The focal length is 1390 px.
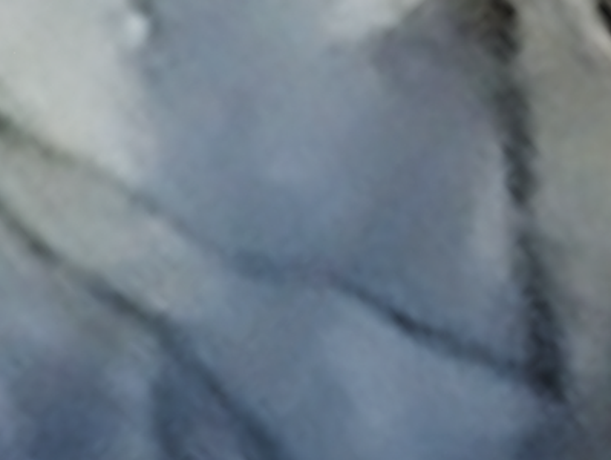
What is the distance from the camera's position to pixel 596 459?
142 millimetres

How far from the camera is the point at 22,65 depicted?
138mm

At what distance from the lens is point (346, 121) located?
13.9cm

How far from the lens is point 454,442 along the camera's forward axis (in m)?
0.138

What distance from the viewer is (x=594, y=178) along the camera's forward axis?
0.141 metres

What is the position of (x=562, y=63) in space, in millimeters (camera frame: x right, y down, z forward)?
(26, -17, 141)

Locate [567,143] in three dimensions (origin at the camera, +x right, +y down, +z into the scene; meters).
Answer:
(0.026, -0.009, 0.141)

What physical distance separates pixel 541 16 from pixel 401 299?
0.032 meters

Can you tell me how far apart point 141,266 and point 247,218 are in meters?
0.012

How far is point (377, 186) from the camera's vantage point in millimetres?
140

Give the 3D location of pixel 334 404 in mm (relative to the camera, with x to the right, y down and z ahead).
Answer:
(3, 18, 140)

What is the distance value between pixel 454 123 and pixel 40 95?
0.041 metres

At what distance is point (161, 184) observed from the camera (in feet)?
0.449

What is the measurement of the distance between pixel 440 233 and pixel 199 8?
0.033m

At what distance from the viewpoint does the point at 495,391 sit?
0.139m

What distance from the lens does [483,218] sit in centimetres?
14.1

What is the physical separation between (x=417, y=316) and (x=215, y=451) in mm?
25
